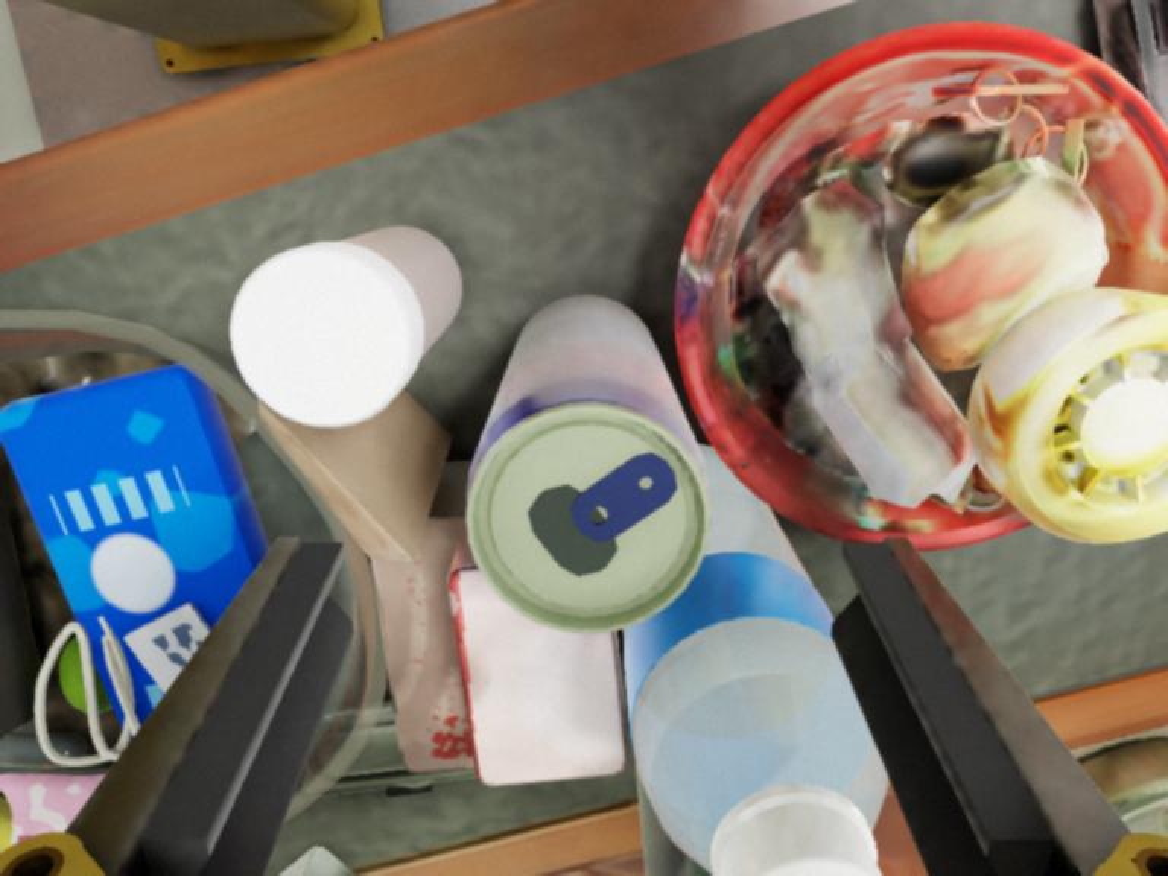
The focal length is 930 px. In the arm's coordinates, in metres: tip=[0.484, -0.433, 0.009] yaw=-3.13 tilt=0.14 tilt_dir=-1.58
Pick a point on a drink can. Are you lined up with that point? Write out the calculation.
Drink can: at (587, 481)
Where the gripper would land: (591, 508)
Offset right in the image ≈ -0.001 m
Offset up in the image ≈ 0.006 m
Image right, in the arm's axes = (cos(yaw), sin(yaw)) = (cos(-3.13), sin(-3.13)) = (-1.000, -0.012)
Image up, in the arm's axes = (-sin(yaw), cos(yaw)) = (0.012, -1.000)
Move = offset right * image right + offset up * image up = -0.001 * (-1.000, -0.012) + 0.006 * (0.012, -1.000) = (0.001, -0.006) m
New position = tip + move = (0.484, -0.433) + (0.001, -0.006) = (0.485, -0.439) m
Distance to move = sqrt(0.001^2 + (-0.006)^2) = 0.006 m
Lined up (within 0.02 m)? 0.006 < 0.02, so yes
